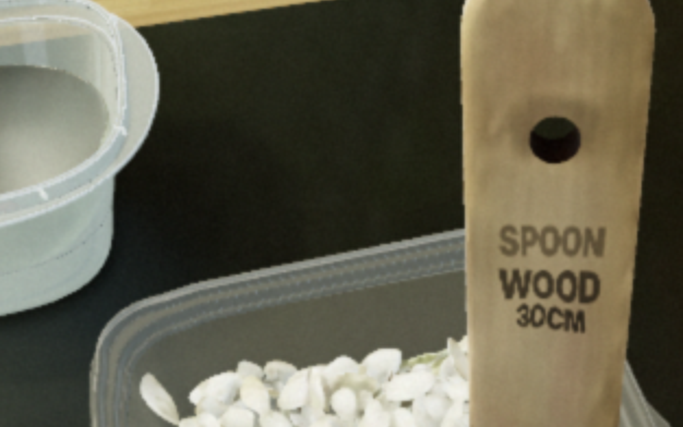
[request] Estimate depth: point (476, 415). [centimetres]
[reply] 14.8
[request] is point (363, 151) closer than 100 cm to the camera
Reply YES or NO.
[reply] YES
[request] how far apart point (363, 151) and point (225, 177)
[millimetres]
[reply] 72
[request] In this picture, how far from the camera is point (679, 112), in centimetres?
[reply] 57.0
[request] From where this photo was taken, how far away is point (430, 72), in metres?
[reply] 0.620
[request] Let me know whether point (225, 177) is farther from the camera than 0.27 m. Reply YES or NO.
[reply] YES
